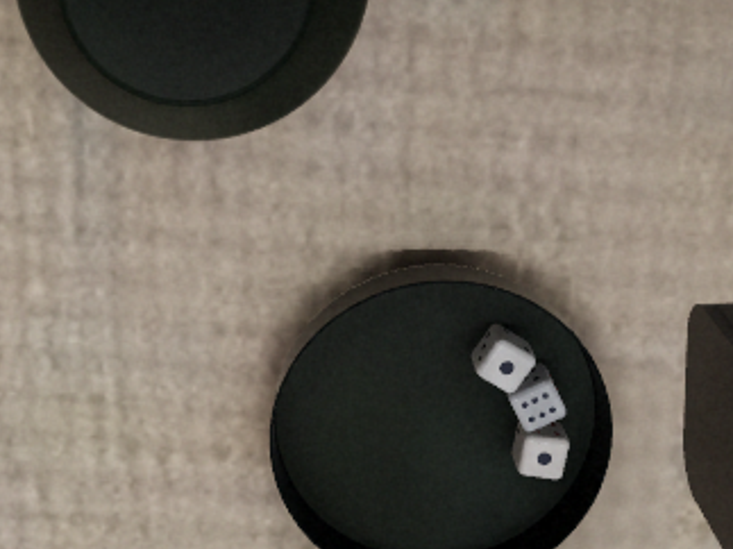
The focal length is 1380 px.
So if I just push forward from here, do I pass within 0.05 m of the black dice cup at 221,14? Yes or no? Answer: Yes
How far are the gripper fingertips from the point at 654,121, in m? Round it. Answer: It measures 0.20 m.
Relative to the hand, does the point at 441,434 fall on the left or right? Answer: Confirmed: right.
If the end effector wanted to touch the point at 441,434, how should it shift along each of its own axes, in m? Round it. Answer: Move 0.04 m right, 0.10 m down and 0.17 m forward.
